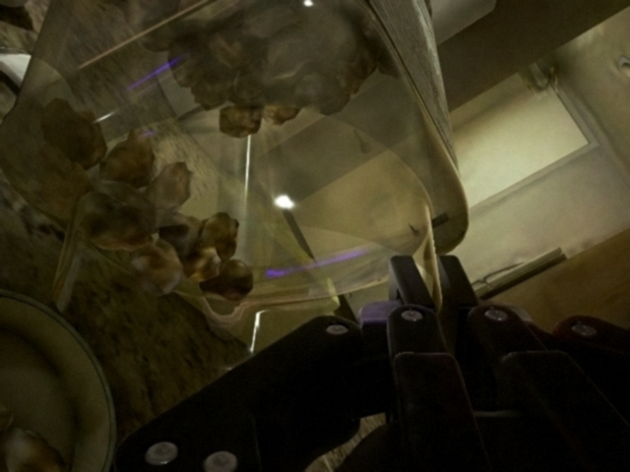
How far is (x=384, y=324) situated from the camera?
5.26 inches

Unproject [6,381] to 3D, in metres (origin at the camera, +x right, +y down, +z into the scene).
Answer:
(-0.101, 0.048, 0.178)

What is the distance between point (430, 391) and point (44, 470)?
0.119 meters

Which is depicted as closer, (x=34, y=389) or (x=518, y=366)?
(x=518, y=366)

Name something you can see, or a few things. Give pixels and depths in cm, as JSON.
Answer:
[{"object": "walnut", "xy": [156, 262], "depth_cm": 18.3}]

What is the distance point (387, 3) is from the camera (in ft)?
0.484

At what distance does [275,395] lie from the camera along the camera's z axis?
0.101m

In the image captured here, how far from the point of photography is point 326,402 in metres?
0.122

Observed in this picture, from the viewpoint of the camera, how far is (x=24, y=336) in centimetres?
19.3

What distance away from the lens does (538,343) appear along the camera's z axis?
4.47 inches

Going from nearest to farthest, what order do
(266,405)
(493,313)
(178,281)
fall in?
1. (266,405)
2. (493,313)
3. (178,281)

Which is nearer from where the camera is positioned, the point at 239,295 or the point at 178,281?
the point at 178,281

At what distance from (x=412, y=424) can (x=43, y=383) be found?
15.5 centimetres

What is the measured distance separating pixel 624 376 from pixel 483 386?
30 mm

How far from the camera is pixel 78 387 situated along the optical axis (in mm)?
197

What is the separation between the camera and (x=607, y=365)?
112 mm

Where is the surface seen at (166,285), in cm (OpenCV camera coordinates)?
(-4.9, 1.7, 18.1)

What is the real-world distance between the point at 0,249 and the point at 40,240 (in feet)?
0.077
